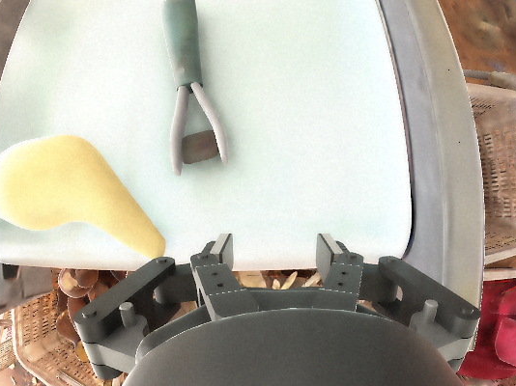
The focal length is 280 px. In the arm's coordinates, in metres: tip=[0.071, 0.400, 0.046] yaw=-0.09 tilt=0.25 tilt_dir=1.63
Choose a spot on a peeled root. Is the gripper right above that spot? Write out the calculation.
Peeled root: at (87, 189)
Where the gripper would land: (275, 241)
Gap right in the picture ≈ -0.132 m
Gap up in the picture ≈ 0.041 m
Picture right, in the arm's axes = (cos(yaw), sin(yaw)) = (cos(-0.09), sin(-0.09)) = (0.996, -0.090)
Picture up, in the arm's axes = (-sin(yaw), cos(yaw)) = (0.090, 0.996)
Move = gap right · picture right + gap up · picture up = -0.132 · (0.996, -0.090) + 0.041 · (0.090, 0.996) = (-0.128, 0.053) m
Target = tip + move = (0.071, 0.400) + (-0.128, 0.053) = (-0.057, 0.453) m
Length of the move = √((-0.128)² + 0.053²) = 0.139 m
Lined up (within 0.02 m)? 0.139 ≥ 0.02, so no
